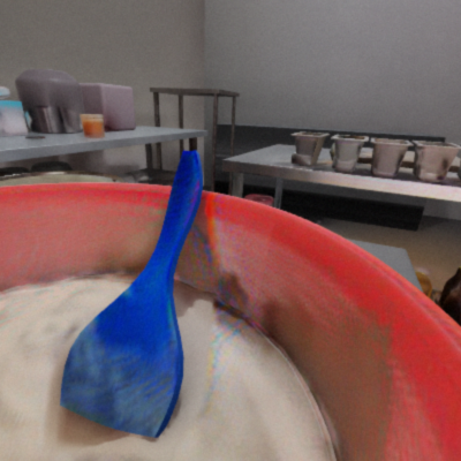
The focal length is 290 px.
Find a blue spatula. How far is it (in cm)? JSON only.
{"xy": [122, 388], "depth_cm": 14.4}
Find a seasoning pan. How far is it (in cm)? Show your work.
Position in the image: (349, 153)
Endpoints: (349, 135), (349, 172)
Span in pixels = 172 - 135 = 37 px
Actual span ~ 11.1 cm
Distance = focal length * actual span / span in pixels = 290 * 11.1 / 37 = 87.0 cm
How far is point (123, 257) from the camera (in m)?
0.239
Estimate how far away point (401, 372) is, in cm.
9.4
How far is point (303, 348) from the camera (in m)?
0.156
